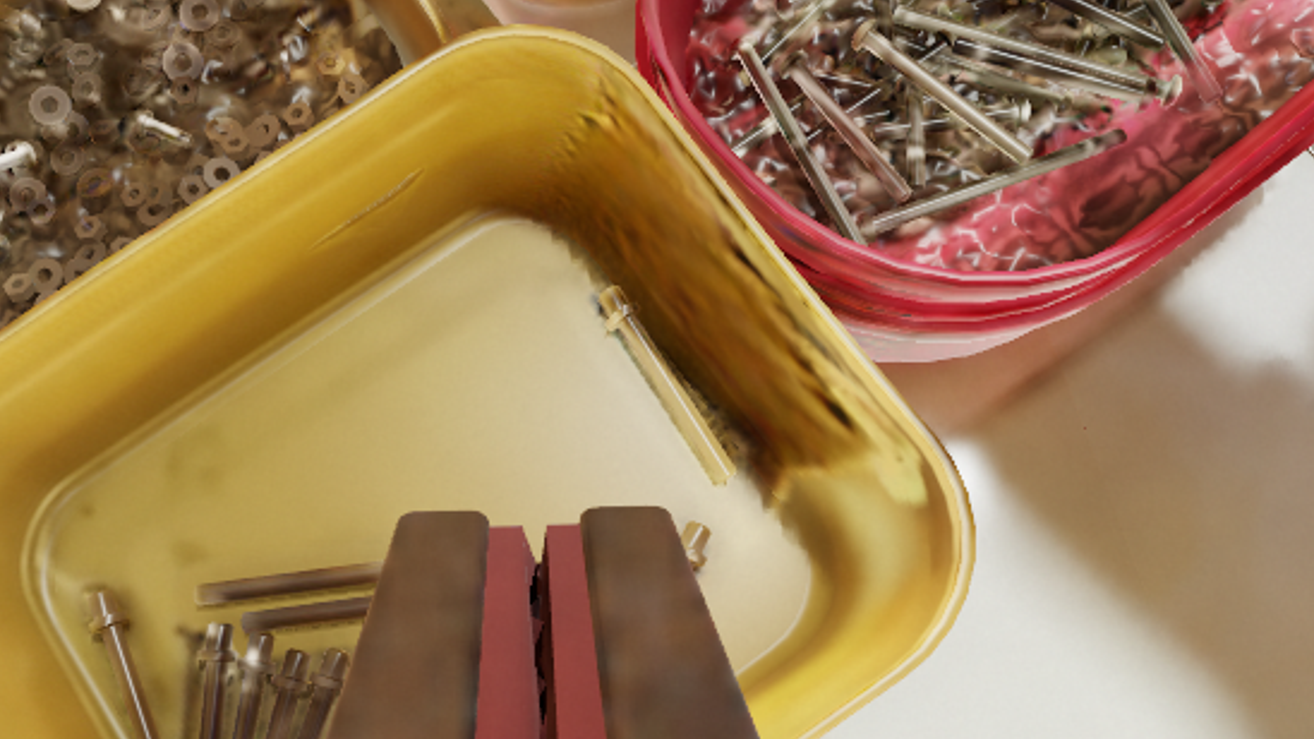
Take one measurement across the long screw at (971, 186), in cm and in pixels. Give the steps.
True size ~ 6.4 cm
Endpoints: (861, 230), (1119, 129)
Apparent size = sqrt((1119 - 861)**2 + (230 - 129)**2) = 277 px
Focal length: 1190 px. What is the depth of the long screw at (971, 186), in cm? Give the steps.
Distance from the camera = focal length * true size / apparent size = 1190 * 6.4 / 277 = 27.5 cm
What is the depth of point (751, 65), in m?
0.286
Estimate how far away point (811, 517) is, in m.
0.296
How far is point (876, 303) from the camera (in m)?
0.260
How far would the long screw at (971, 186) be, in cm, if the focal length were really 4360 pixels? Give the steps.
Distance from the camera = focal length * true size / apparent size = 4360 * 6.4 / 277 = 100.7 cm
